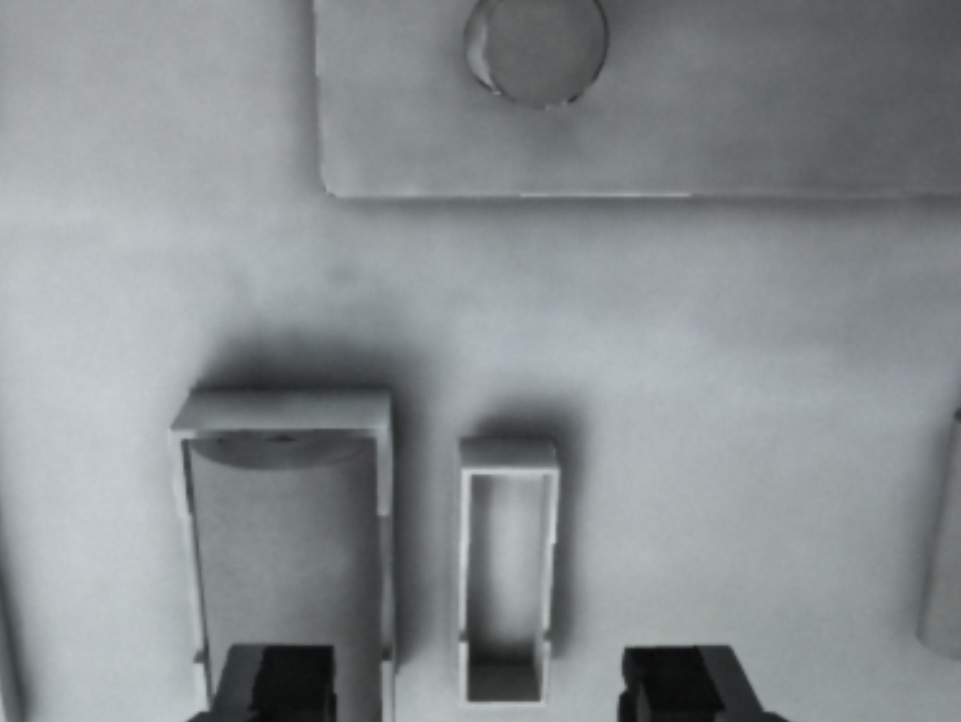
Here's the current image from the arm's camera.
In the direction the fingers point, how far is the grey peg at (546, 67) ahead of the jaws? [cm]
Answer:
1.3 centimetres
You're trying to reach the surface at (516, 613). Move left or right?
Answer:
Right
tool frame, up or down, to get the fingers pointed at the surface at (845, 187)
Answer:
Up
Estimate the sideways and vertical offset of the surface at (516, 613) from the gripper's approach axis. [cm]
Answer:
1.2 centimetres to the right and 2.8 centimetres down
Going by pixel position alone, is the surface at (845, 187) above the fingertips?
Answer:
Yes
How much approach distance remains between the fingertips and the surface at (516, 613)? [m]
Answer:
0.060 metres
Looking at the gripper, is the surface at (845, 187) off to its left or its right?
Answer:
Right
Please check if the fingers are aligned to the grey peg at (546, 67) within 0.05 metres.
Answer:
No
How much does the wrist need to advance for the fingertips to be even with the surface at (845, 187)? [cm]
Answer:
4.9 centimetres
